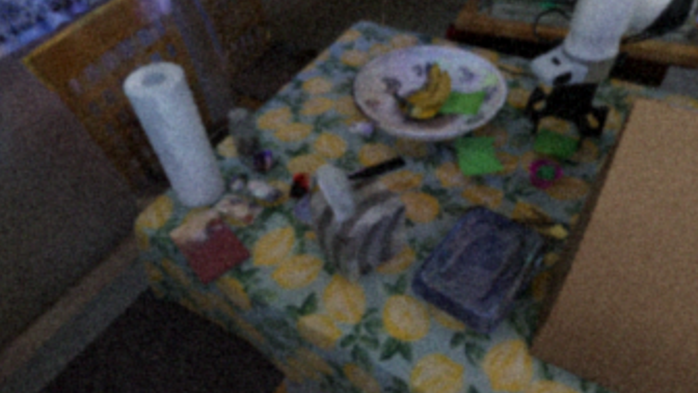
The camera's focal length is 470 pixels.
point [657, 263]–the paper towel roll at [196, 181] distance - 75 cm
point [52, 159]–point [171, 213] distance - 72 cm
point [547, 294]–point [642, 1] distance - 50 cm
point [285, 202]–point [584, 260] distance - 57 cm
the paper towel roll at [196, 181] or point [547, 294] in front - Point [547, 294]
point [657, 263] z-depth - 53 cm
